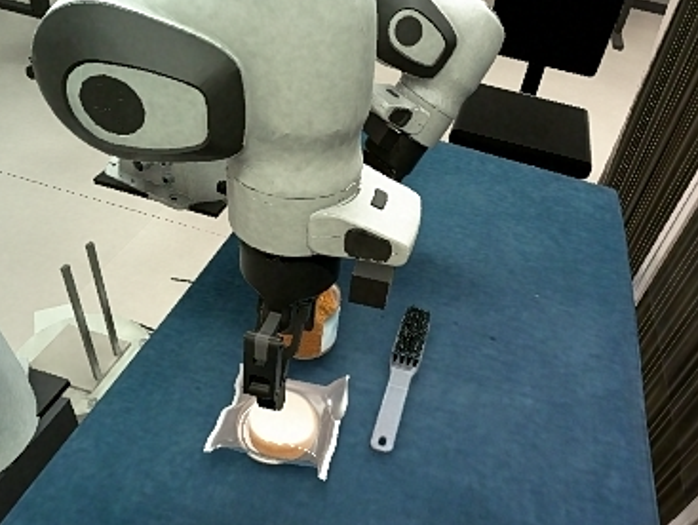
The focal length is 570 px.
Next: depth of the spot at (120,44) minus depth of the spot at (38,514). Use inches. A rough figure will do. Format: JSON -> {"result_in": -10}
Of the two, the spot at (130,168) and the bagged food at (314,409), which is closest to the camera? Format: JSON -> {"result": "bagged food at (314,409)"}
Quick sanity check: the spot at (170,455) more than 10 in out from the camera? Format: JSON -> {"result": true}
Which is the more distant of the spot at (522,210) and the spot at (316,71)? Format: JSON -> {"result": "spot at (522,210)"}
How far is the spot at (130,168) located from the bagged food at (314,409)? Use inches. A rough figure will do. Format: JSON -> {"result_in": 21}
